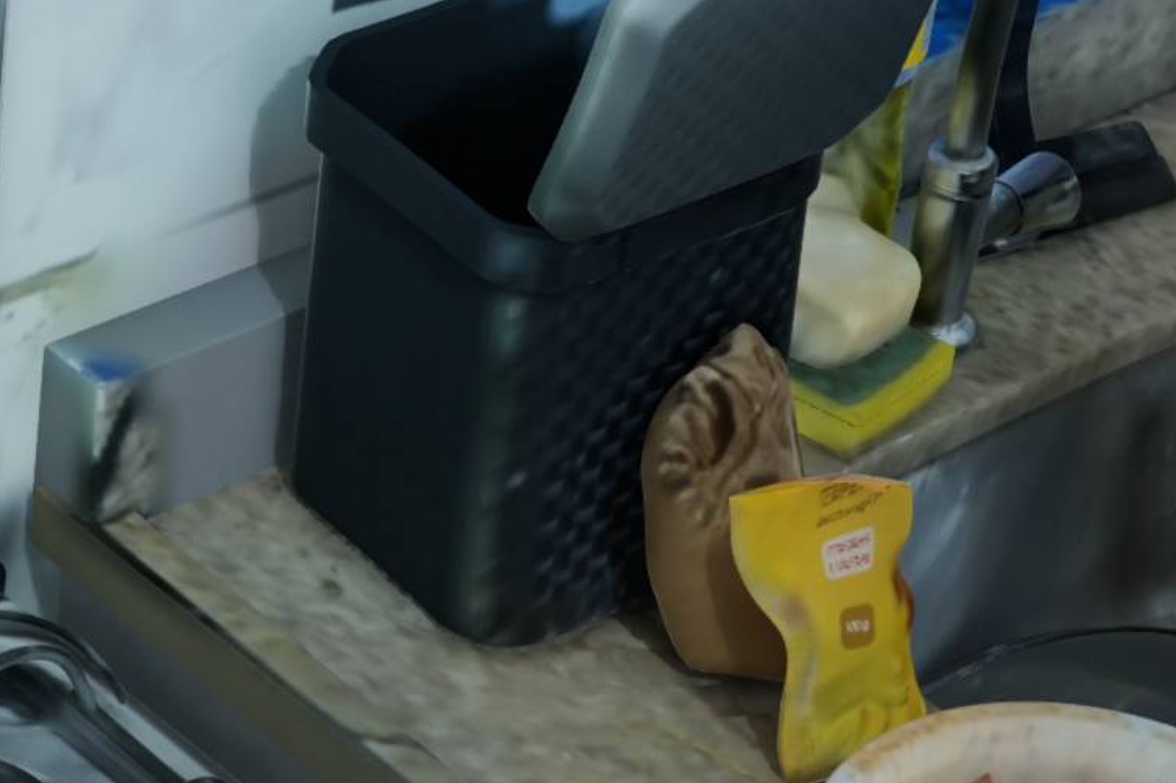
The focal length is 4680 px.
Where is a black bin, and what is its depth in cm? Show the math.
Pixel: (555, 207)
Endpoints: (311, 70), (798, 275)
Size in the image = sqrt((798 - 311)^2 + (275 - 70)^2) = 528 px
Physical size: about 20.9 cm
Depth = focal length * physical size / size in the image = 4680 * 20.9 / 528 = 185.2 cm
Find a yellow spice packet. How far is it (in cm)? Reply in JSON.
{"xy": [848, 558], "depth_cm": 178.4}
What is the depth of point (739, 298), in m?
1.83
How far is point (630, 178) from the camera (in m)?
1.71
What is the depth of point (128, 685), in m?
1.92
